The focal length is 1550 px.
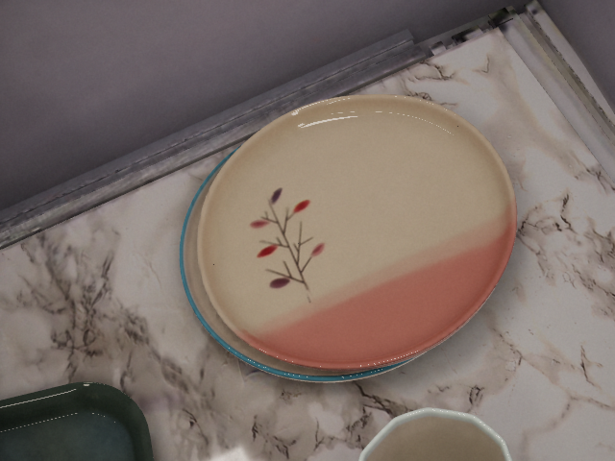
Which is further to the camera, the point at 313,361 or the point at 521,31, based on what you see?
the point at 521,31

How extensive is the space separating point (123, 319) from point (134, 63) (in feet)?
0.587

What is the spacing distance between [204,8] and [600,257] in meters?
0.313

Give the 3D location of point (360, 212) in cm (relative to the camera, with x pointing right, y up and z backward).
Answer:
(3.5, 1.2, -100.9)

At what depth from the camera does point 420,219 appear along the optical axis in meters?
0.996

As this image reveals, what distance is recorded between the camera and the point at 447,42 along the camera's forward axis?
1.165m

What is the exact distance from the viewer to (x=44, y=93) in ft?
3.438

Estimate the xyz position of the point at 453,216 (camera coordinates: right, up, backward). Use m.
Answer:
(0.093, 0.009, -0.992)

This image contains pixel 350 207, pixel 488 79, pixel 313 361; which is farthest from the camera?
pixel 488 79

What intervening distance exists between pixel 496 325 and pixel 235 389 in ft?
0.557

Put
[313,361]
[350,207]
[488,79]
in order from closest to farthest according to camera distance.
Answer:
[313,361] < [350,207] < [488,79]

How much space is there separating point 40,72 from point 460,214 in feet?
0.967

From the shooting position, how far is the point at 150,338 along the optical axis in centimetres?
100.5

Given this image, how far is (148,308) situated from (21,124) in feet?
0.527

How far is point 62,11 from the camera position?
0.997 metres

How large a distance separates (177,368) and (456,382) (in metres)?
0.179

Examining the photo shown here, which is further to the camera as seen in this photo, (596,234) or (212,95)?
(212,95)

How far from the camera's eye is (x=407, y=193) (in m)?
1.009

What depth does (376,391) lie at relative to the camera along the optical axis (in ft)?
3.164

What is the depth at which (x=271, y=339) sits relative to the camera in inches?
38.23

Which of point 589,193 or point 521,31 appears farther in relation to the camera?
point 521,31

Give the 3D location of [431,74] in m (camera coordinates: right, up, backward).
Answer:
(0.088, 0.111, -1.095)

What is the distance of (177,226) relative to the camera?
1.051 m
